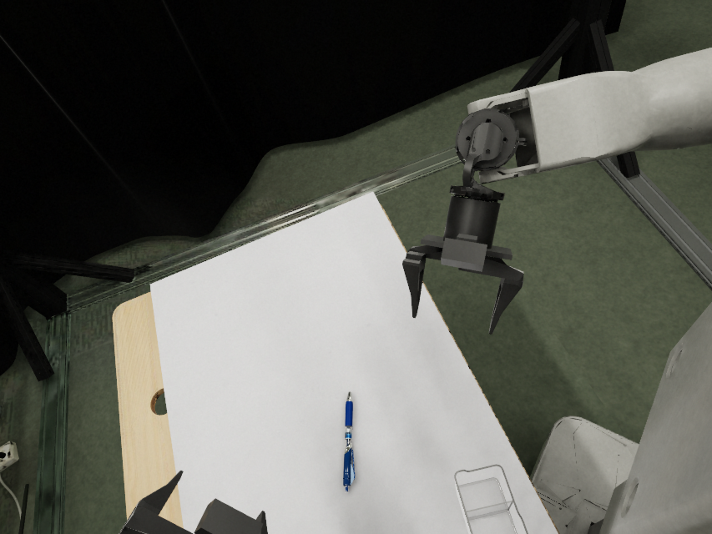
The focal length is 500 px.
**Now find how far pixel (x=242, y=147) is from the blue click pen @ (x=347, y=457).**
Just about 144 centimetres.

**I want to know how far pixel (x=545, y=516) is from the camera.**
67 centimetres, roughly.

**Estimate depth: the clear pen holder @ (x=496, y=516).**
Close to 68 centimetres.

**how far away is the blue click pen @ (x=347, y=457) from the camera in this shot**
Somewhere near 74 centimetres.

**Seen from the camera, which is farther off, pixel (x=246, y=148) or pixel (x=315, y=370)?**
That would be pixel (x=246, y=148).

**What distance separates pixel (x=115, y=66) from the camera?**
Roughly 131 centimetres.

